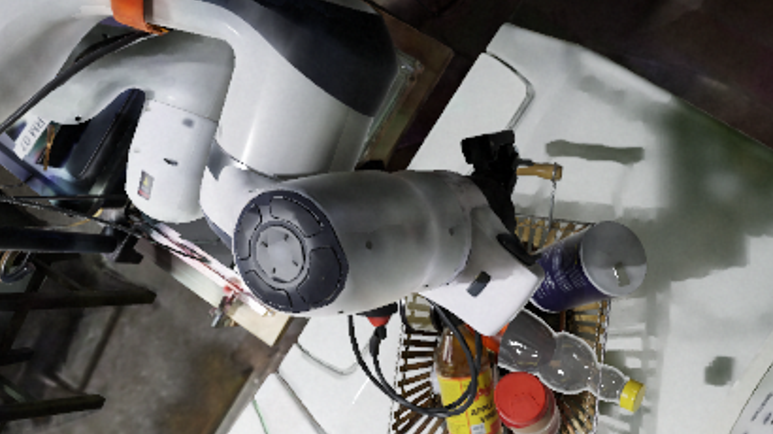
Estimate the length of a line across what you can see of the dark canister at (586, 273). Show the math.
Real size ≈ 8.0 cm
Opposite edges: (577, 232), (593, 301)
Size in the image = √((593 − 577)² + (301 − 232)²) = 71 px
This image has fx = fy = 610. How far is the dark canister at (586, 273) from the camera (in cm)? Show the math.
Distance from the camera = focal length × real size / size in the image = 610 × 8.0 / 71 = 68.7 cm
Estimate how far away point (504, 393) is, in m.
0.73
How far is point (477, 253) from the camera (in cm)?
41.6
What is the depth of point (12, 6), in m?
0.35
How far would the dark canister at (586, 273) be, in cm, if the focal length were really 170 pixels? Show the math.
Distance from the camera = focal length × real size / size in the image = 170 × 8.0 / 71 = 19.2 cm
